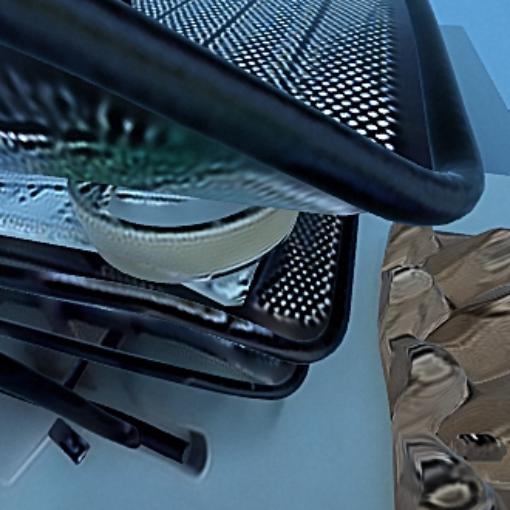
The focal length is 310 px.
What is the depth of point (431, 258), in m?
0.220
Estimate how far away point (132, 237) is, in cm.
9.1
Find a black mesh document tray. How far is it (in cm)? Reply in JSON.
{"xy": [314, 122], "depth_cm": 2.8}
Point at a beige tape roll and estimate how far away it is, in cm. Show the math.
Pixel: (206, 258)
Edge pixels: (82, 226), (271, 252)
Apparent size = √((271 − 82)² + (252 − 226)²) = 191 px
Actual size ≈ 6.2 cm
Distance = focal length × actual size ÷ apparent size = 310 × 6.2 ÷ 191 = 10.1 cm
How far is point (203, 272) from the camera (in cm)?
10.0
